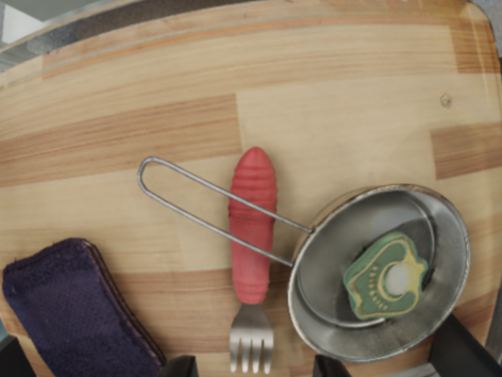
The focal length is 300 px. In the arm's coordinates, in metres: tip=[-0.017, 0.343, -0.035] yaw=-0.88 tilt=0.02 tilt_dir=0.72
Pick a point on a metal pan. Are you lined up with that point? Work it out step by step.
Metal pan: pixel (311, 306)
Spot straight below the gripper: (256, 328)
Error right in the image ≈ 0.031 m
Error up in the image ≈ 0.014 m
Image right, in the arm's axes = (cos(yaw), sin(yaw)) = (cos(-0.88), sin(-0.88)) = (0.637, -0.771)
Image up, in the arm's axes = (-sin(yaw), cos(yaw)) = (0.771, 0.637)
Move = error right × image right + error up × image up = 0.031 × (0.637, -0.771) + 0.014 × (0.771, 0.637) = (0.031, -0.015) m
Goal = tip + move = (-0.017, 0.343) + (0.031, -0.015) = (0.014, 0.328) m
Distance to move = √(0.031² + (-0.015)²) = 0.034 m
Lined up (within 0.02 m)? 0.034 ≥ 0.02, so no
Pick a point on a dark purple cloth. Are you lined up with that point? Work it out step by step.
Dark purple cloth: pixel (74, 304)
Spot straight below the gripper: (256, 328)
Error right in the image ≈ -0.110 m
Error up in the image ≈ 0.009 m
Image right, in the arm's axes = (cos(yaw), sin(yaw)) = (cos(-0.88), sin(-0.88)) = (0.637, -0.771)
Image up, in the arm's axes = (-sin(yaw), cos(yaw)) = (0.771, 0.637)
Move = error right × image right + error up × image up = -0.110 × (0.637, -0.771) + 0.009 × (0.771, 0.637) = (-0.063, 0.091) m
Goal = tip + move = (-0.017, 0.343) + (-0.063, 0.091) = (-0.080, 0.434) m
Distance to move = √((-0.063)² + 0.091²) = 0.111 m
Lined up (within 0.02 m)? 0.111 ≥ 0.02, so no
